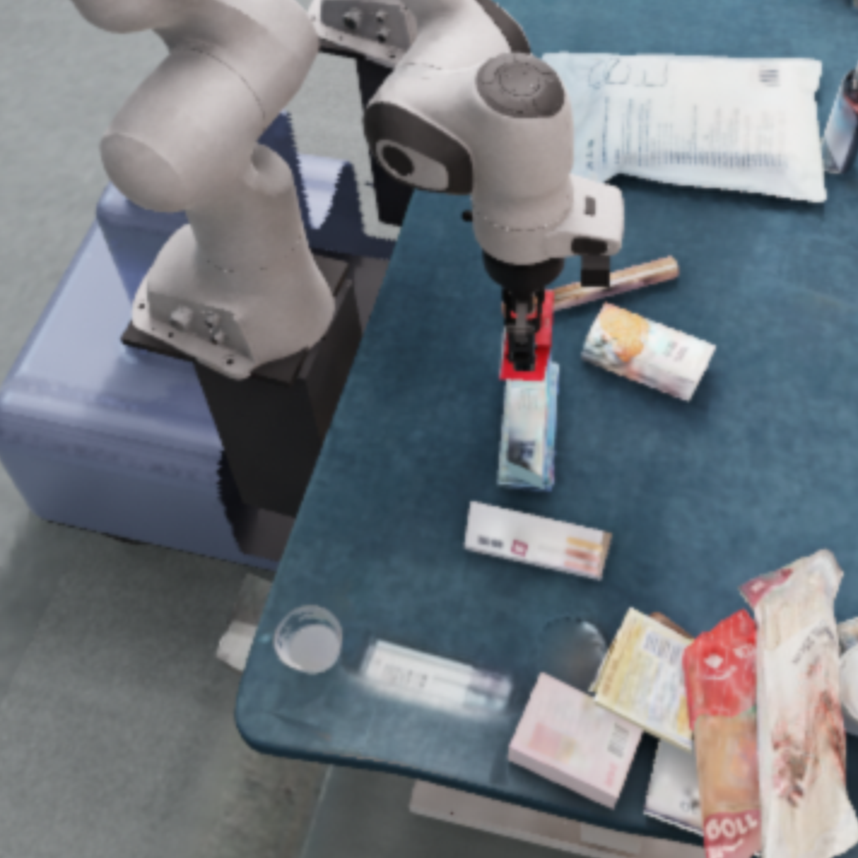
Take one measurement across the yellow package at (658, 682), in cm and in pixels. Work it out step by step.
Physical size: about 9.1 cm
Edges: (636, 727), (682, 636)
Size in the image = sqrt((682 - 636)^2 + (727 - 636)^2) = 102 px
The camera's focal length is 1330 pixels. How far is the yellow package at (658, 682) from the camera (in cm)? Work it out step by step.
Depth = focal length * physical size / size in the image = 1330 * 9.1 / 102 = 118.7 cm
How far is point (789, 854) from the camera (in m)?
1.02
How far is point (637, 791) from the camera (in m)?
1.14
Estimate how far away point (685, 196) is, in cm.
157.5
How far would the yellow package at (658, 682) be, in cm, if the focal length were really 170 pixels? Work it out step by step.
Depth = focal length * physical size / size in the image = 170 * 9.1 / 102 = 15.2 cm
